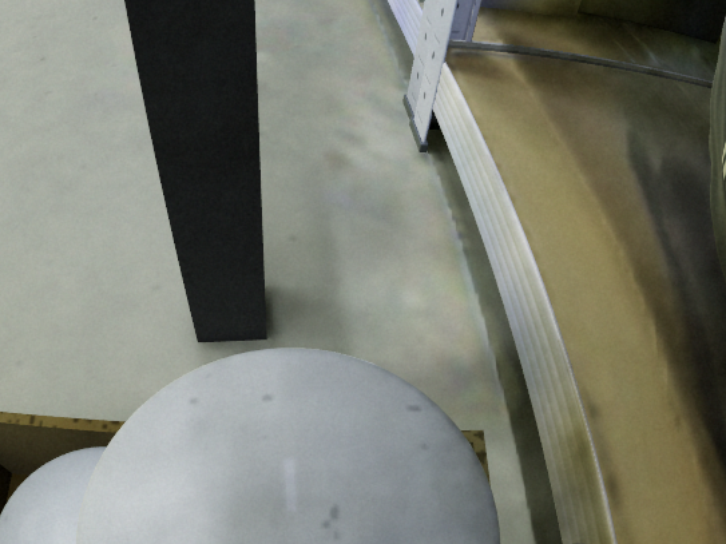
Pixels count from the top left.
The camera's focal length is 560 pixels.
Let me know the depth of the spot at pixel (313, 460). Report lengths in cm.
I'd say 10.8 cm.
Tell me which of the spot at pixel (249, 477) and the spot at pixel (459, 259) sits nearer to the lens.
The spot at pixel (249, 477) is nearer.
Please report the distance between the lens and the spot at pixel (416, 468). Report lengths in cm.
It's 11.0 cm away.
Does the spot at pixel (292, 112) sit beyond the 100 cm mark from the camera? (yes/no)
no
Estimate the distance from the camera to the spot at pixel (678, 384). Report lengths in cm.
24.7 cm or so.
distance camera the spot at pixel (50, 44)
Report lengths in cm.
Roughly 52.6 cm from the viewpoint.
